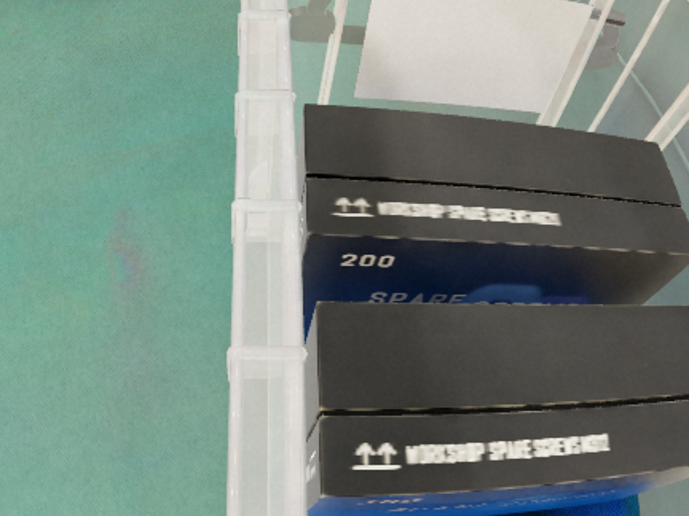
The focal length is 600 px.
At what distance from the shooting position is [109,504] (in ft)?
0.736

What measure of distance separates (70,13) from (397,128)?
12.14 inches

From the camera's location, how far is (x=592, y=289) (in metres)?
0.212

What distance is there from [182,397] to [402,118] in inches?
5.96

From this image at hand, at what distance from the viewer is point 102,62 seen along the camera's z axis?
0.354 metres

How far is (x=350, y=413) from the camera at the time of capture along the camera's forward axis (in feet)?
0.486

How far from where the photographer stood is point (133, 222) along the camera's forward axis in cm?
29.6

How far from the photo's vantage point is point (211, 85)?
0.352 metres

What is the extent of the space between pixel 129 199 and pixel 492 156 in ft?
0.634

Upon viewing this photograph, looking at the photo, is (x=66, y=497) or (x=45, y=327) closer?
(x=66, y=497)

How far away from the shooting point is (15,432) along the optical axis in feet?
0.760

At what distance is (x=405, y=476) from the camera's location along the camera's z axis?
140 millimetres

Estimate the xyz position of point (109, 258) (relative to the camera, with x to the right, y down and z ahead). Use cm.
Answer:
(-11.6, 0.0, 28.3)

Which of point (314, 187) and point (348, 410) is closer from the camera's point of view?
point (348, 410)

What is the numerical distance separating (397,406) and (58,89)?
30.4 cm

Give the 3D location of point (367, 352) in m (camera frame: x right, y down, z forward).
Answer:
(0.006, 0.024, 0.155)

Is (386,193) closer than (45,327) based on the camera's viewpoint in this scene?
Yes
